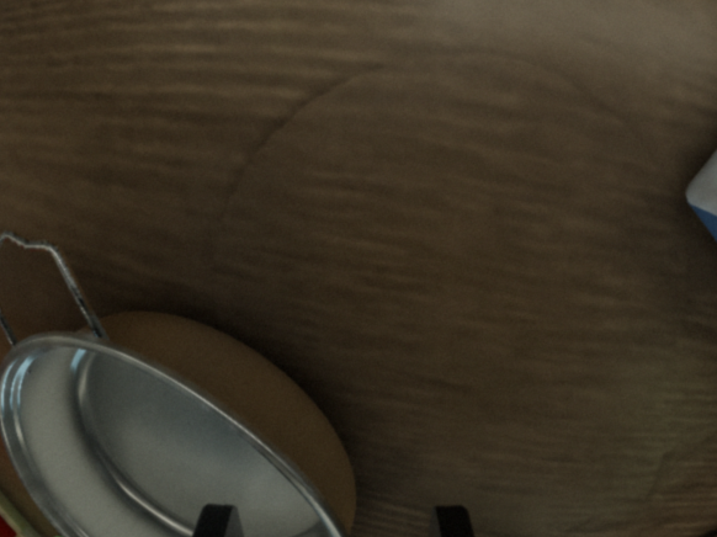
how far do I still have to push forward to be even with the steel pot @ 110,431
Use a full sentence.

The remaining forward travel before the fingers are even with the steel pot @ 110,431 is 4.0 centimetres.

What is the projected distance from the fingertips to the surface at 141,81 along the approach direction? Use a full sentence.

Measured along the approach axis, the fingertips are short of the surface at 141,81 by 3.6 centimetres.

How far away along the pointing direction is the surface at 556,508 from the gripper fingertips? Use a full sentence.

Projected onto the approach axis, the distance from the fingertips to the surface at 556,508 comes to 1.4 centimetres.

How far to the left or right of where the gripper is pointing is the steel pot @ 110,431? Use a full sentence.

Relative to the jaws, the side-to-side position of the steel pot @ 110,431 is 7.1 centimetres left.

